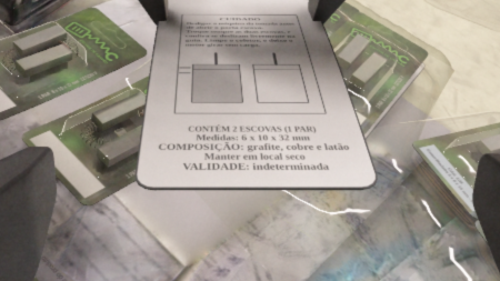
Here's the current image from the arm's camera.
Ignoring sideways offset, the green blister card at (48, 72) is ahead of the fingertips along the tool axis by 9 in.
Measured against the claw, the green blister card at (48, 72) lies left.
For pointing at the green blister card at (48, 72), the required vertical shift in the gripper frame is down.
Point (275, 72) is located 3 in from the end effector's fingertips.
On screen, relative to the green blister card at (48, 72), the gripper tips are lower.
